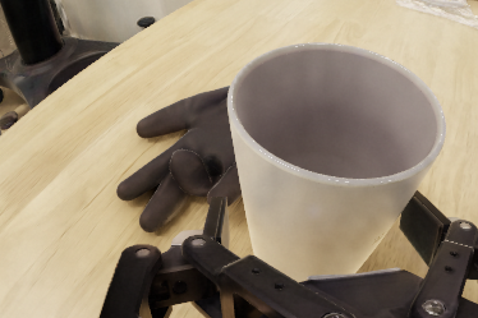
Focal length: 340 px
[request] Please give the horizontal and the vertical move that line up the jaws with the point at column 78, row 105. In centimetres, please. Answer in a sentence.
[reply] Adjust 22 centimeters to the left and 2 centimeters up.
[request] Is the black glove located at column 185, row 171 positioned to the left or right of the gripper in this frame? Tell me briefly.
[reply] Left, as far as I can tell.
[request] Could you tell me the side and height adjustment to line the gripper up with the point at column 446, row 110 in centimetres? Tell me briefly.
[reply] About 17 centimeters to the right and 2 centimeters up.
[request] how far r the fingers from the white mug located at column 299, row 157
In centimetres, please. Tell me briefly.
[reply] Around 4 centimeters, I'd say.
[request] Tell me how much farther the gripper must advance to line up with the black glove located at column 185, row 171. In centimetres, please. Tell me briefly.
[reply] 7 centimeters from the fingertips.
